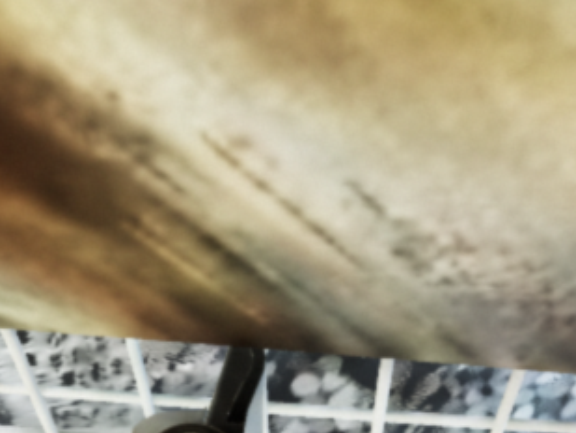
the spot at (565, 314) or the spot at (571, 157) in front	the spot at (571, 157)
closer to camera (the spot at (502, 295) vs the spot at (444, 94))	the spot at (444, 94)
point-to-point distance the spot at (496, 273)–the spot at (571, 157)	2 cm
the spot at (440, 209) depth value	11 cm
